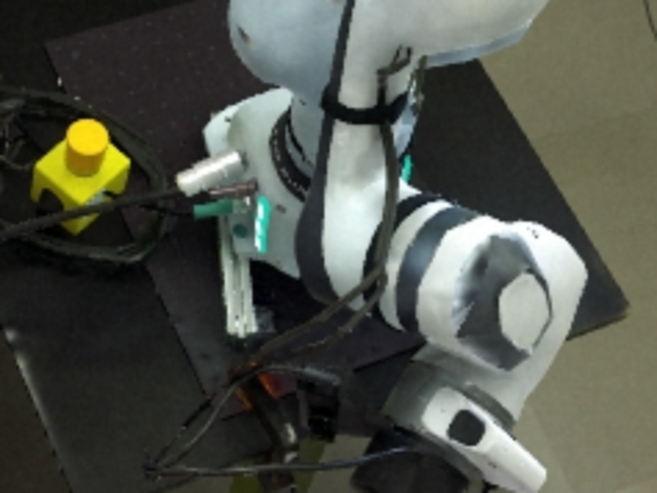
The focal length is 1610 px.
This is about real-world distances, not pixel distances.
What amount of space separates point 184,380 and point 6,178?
0.28 metres

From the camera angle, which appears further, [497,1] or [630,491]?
[630,491]

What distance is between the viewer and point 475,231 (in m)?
1.08

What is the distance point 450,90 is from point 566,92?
3.650 ft

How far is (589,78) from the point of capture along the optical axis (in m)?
2.84

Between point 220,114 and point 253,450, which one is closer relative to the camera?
point 253,450

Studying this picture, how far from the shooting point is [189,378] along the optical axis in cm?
152.1

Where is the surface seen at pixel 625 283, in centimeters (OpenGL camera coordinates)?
(47.5, -6.0, -259.3)

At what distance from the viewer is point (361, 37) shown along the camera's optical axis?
1055mm

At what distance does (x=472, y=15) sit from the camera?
98.3 cm

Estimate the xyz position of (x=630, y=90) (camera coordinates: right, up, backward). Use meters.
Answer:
(0.532, 0.276, -2.843)

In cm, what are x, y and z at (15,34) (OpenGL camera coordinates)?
(-32.9, 22.3, -168.5)

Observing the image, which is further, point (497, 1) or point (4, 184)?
point (4, 184)

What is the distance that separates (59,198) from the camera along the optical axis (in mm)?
1544

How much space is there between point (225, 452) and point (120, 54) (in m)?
0.45

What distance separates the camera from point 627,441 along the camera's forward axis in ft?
8.02

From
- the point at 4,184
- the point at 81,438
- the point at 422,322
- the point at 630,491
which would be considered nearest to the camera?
the point at 422,322

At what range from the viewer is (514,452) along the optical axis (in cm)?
109.1

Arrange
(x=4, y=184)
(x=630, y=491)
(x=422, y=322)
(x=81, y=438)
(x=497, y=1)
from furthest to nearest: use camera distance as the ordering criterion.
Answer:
1. (x=630, y=491)
2. (x=4, y=184)
3. (x=81, y=438)
4. (x=422, y=322)
5. (x=497, y=1)

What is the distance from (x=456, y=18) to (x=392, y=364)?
632 mm

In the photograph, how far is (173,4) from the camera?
174.0 centimetres

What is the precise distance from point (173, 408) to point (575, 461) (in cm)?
105.7

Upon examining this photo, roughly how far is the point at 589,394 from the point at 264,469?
4.931 feet
